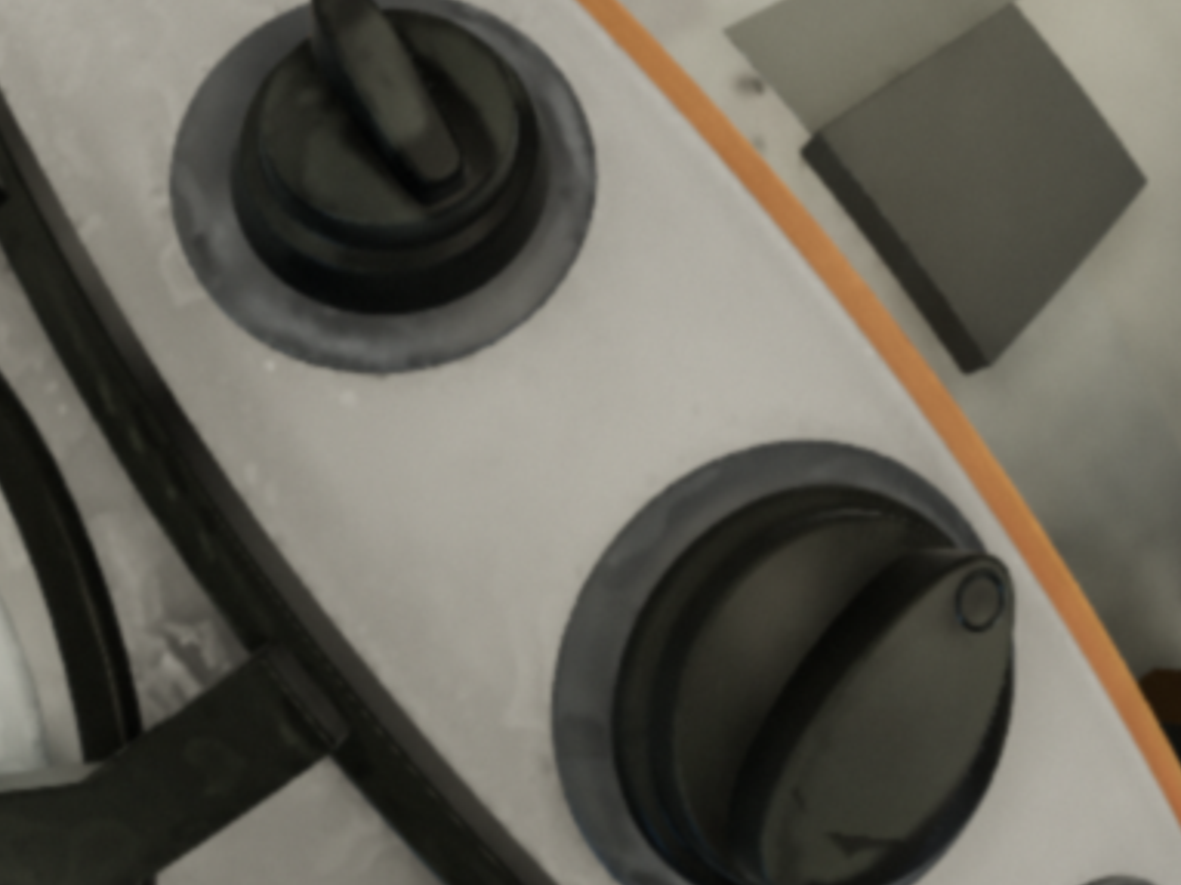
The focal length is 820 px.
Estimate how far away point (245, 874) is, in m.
0.07
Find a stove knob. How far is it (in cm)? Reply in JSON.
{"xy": [390, 118], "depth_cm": 7.3}
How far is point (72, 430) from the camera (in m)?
0.08
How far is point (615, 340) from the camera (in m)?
0.09
